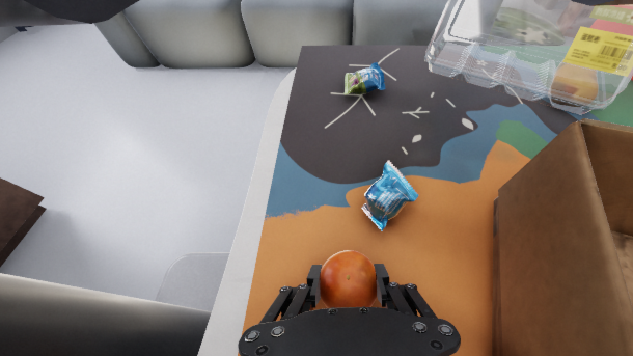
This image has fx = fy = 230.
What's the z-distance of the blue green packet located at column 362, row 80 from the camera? approximately 28.9 cm
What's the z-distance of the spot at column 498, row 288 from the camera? approximately 15.4 cm
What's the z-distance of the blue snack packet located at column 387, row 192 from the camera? approximately 18.5 cm
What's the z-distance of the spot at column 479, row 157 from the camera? approximately 23.1 cm
